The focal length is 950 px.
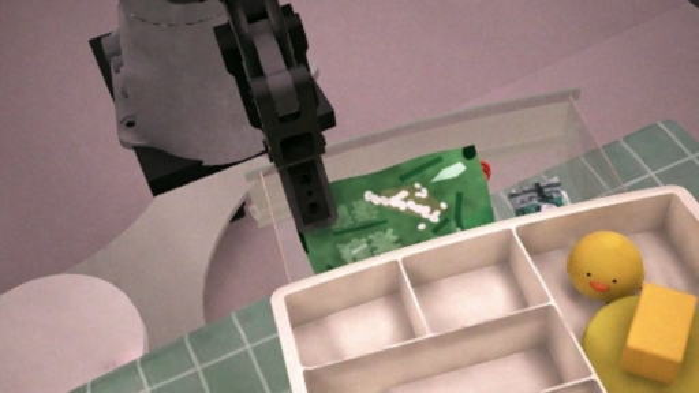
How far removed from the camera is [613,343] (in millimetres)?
433

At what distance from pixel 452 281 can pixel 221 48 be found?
6.52 inches

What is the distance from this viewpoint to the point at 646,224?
1.591 ft

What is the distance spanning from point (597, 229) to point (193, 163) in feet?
1.337

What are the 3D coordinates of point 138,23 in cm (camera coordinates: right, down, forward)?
(-15.9, -13.1, 71.5)

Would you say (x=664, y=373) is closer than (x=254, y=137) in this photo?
Yes

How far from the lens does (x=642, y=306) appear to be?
0.418 meters

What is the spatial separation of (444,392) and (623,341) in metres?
0.085

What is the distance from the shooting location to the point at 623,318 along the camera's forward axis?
0.441 meters

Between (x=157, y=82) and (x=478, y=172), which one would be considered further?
(x=157, y=82)

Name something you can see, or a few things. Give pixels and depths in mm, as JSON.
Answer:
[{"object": "yellow toy chick", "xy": [594, 272], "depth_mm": 448}, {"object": "yellow block", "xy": [661, 344], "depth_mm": 406}]

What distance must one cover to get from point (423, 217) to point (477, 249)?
35 mm

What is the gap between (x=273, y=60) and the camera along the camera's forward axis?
0.398 m

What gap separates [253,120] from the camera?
0.440 m

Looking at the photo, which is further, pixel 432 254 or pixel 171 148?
pixel 171 148

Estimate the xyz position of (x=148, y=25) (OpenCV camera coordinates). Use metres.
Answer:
(-0.151, -0.128, 0.708)

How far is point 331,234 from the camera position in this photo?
48.4cm

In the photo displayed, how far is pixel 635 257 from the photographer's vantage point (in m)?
0.448
